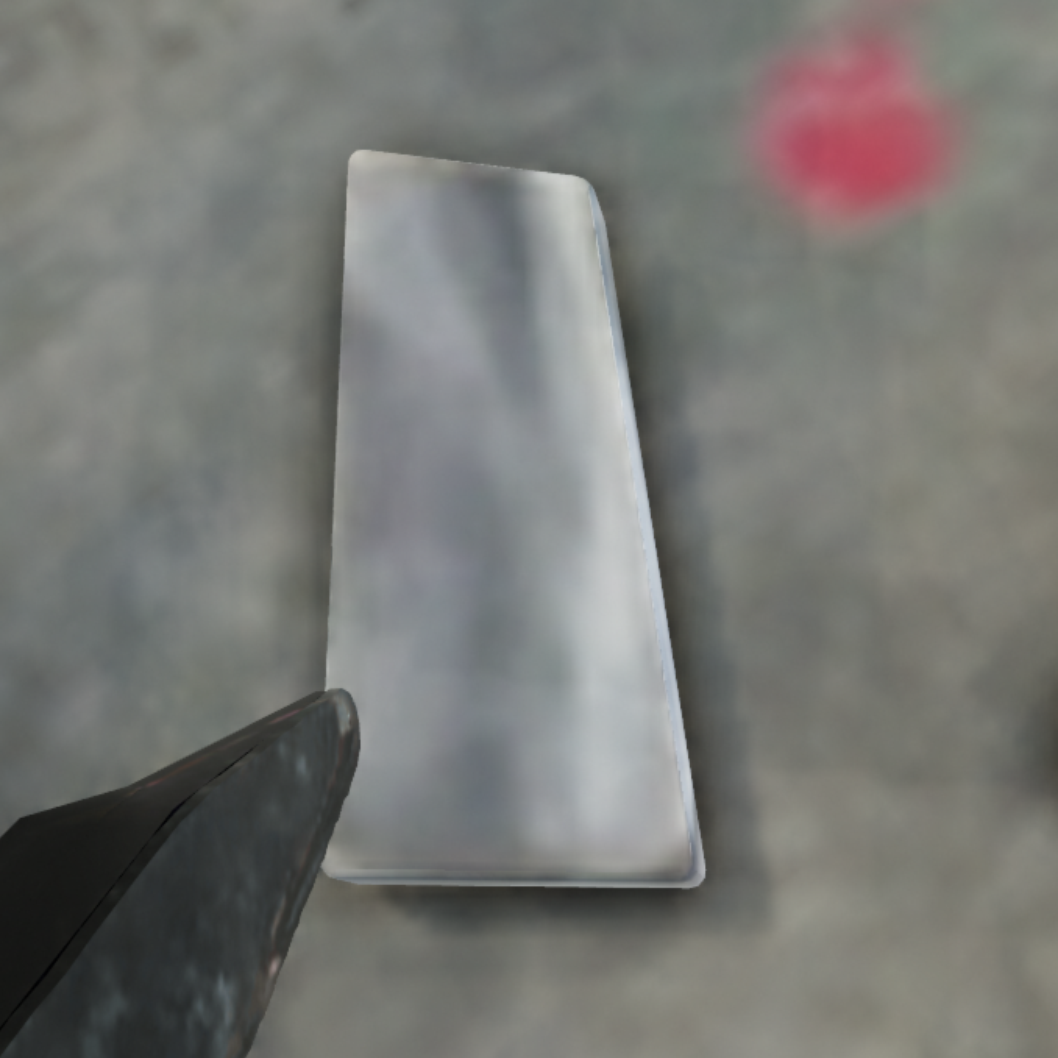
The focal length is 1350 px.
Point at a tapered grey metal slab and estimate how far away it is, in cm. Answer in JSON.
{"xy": [492, 303], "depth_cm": 23.3}
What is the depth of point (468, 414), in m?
0.23
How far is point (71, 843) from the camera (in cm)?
9.0
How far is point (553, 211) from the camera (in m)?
0.24
